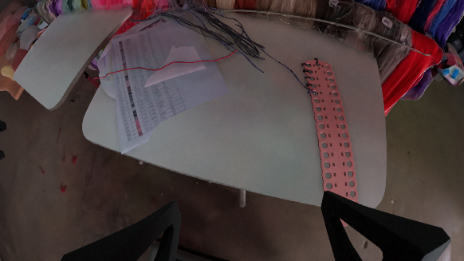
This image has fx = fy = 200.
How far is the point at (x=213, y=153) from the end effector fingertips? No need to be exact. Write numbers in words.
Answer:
eighteen centimetres
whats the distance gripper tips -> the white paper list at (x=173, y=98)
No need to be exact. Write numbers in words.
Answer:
twenty-seven centimetres
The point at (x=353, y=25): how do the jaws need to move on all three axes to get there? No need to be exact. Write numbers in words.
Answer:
twenty-four centimetres right; eighteen centimetres up; twenty-nine centimetres forward
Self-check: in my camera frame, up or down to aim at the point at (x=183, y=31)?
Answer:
up
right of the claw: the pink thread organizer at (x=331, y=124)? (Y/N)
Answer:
Y
